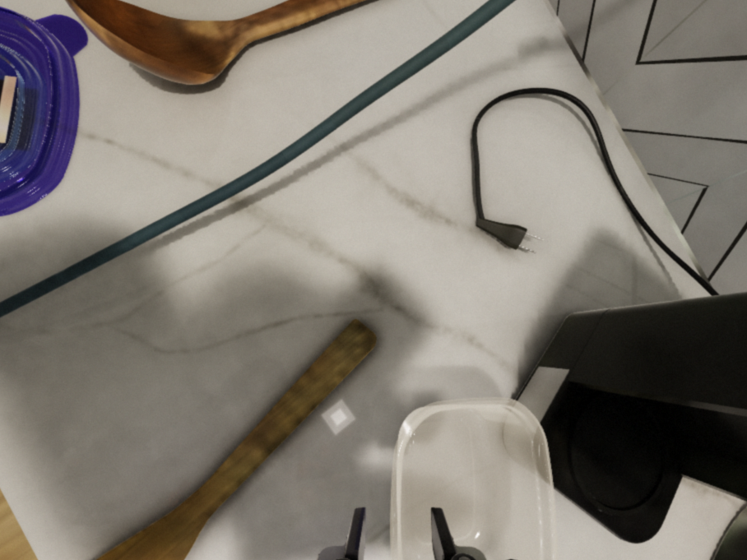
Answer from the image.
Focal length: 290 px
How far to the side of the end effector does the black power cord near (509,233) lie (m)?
About 0.106 m right, I think.

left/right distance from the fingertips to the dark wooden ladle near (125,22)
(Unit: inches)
Approximately 8.1 in left.

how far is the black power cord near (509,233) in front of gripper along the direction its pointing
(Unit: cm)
Close to 8.8 cm.

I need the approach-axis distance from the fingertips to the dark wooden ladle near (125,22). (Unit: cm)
1.2 cm ahead.

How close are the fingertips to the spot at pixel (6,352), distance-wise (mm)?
Roughly 288 mm.

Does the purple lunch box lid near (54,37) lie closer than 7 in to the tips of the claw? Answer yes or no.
No

